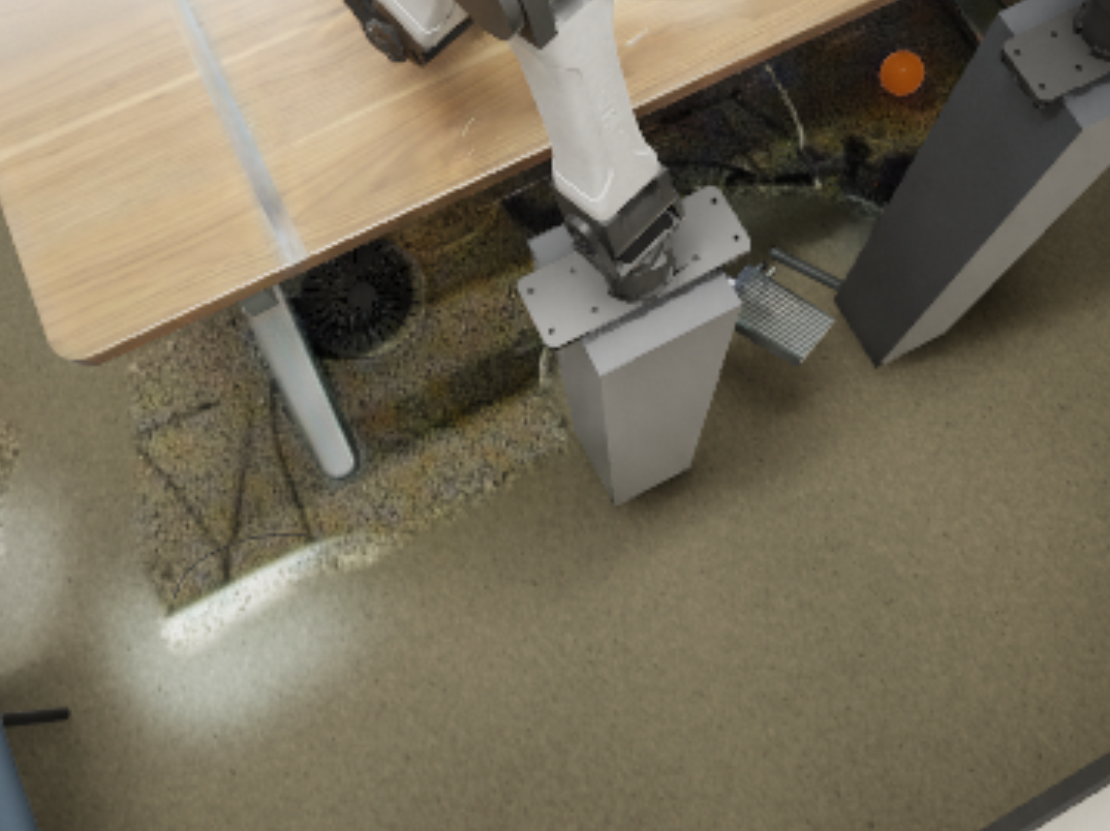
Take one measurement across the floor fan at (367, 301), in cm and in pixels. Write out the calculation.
True size ≈ 21.6 cm
Endpoints: (307, 329), (423, 276)
Size in the image = sqrt((423 - 307)^2 + (329 - 276)^2) = 128 px
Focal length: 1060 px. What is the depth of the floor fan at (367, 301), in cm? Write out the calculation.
Distance from the camera = focal length * true size / size in the image = 1060 * 21.6 / 128 = 178.9 cm
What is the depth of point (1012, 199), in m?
1.15
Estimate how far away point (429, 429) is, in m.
1.78
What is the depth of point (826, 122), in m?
1.94
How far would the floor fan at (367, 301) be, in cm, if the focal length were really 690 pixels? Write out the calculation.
Distance from the camera = focal length * true size / size in the image = 690 * 21.6 / 128 = 116.4 cm
